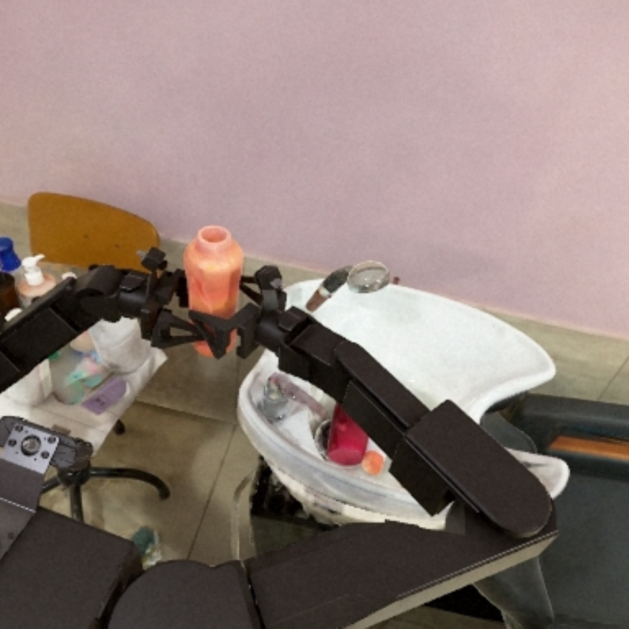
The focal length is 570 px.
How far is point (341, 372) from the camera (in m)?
0.736
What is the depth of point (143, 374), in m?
1.418
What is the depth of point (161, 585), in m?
0.518
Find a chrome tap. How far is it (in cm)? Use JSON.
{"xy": [276, 385], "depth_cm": 89.5}
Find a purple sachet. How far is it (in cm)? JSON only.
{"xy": [108, 390], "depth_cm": 133.7}
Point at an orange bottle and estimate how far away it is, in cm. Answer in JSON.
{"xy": [207, 282], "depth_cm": 78.5}
